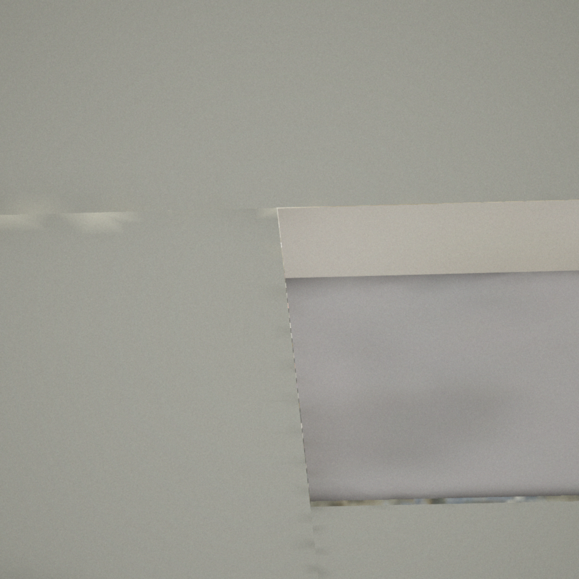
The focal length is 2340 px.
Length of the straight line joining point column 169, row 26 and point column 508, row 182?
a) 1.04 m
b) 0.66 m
b
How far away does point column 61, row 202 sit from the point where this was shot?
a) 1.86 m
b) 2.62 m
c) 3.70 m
c
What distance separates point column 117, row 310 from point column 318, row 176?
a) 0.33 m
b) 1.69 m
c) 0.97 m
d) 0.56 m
d
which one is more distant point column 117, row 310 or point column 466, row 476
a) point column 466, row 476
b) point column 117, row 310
a
